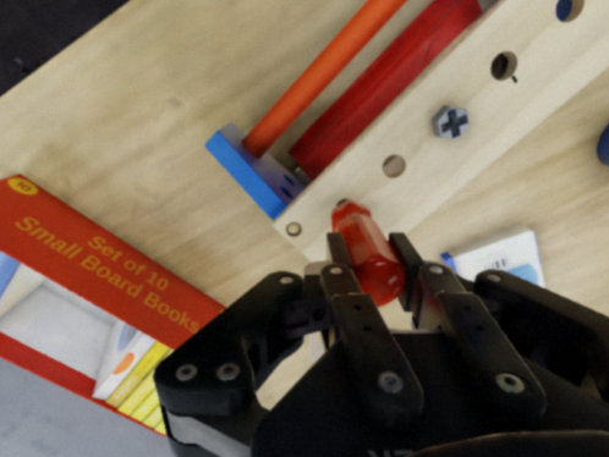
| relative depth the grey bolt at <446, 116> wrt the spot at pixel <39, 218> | -4.3 inches |
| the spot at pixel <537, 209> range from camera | 14.4 inches |
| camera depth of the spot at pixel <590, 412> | 2.8 inches |
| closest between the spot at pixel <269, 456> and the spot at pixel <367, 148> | the spot at pixel <269, 456> |
